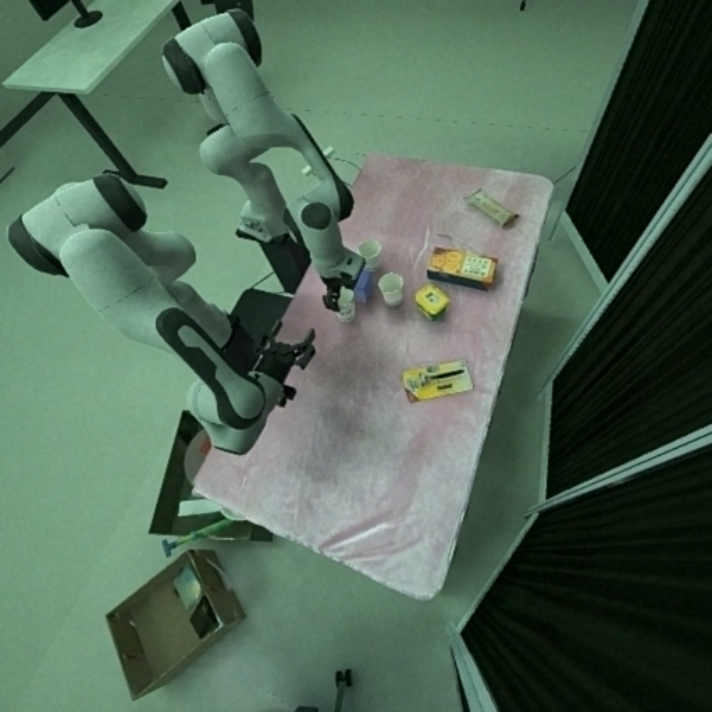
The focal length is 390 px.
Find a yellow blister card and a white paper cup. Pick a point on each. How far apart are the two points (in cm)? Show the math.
Yellow blister card: pixel (417, 390), depth ~ 111.9 cm
White paper cup: pixel (388, 281), depth ~ 124.1 cm
Difference across the image ~ 33.9 cm
Depth difference = 124.1 - 111.9 = 12.2 cm
Straight-line distance = sqrt(difference across the image**2 + depth difference**2) = sqrt(33.9**2 + 12.2**2) = 36.0 cm
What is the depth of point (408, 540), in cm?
95.6
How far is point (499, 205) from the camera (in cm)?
134.8
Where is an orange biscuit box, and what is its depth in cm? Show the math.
Position in the image: (463, 274)
Edges: (429, 261), (493, 275)
Span in the image = sqrt((493 - 429)**2 + (275 - 261)**2) = 66 px
Physical span ~ 19.9 cm
Distance from the camera = focal length * physical span / span in the image = 390 * 19.9 / 66 = 117.6 cm
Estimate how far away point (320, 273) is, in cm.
100.3
